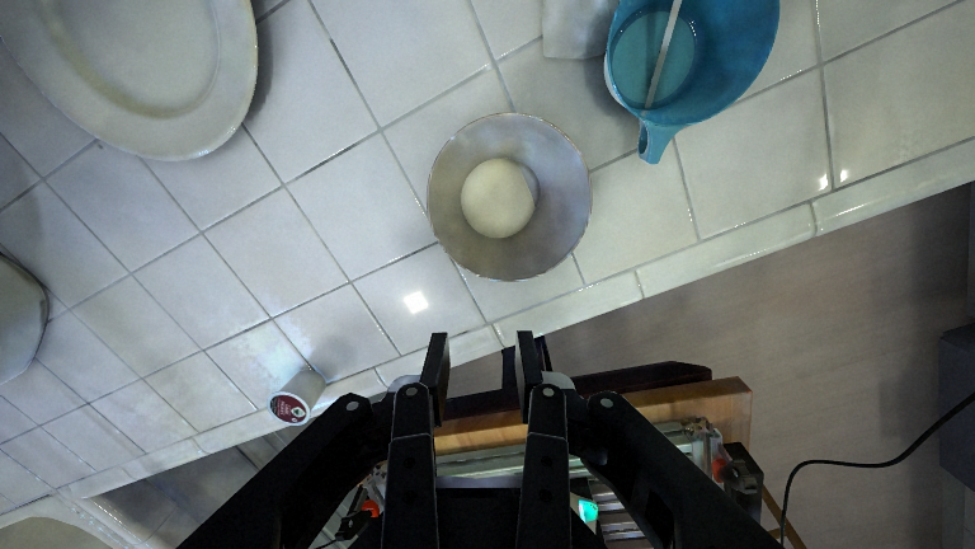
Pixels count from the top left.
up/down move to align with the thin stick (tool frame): Up by 167 mm.
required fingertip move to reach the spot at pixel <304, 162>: Left by 168 mm / up by 71 mm / forward by 188 mm.
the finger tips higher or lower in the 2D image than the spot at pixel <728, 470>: Higher.
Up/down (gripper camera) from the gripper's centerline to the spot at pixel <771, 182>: Up.
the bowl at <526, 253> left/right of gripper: Right.
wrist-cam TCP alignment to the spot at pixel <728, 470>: Right by 289 mm / down by 274 mm.
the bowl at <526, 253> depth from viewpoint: 290 mm.
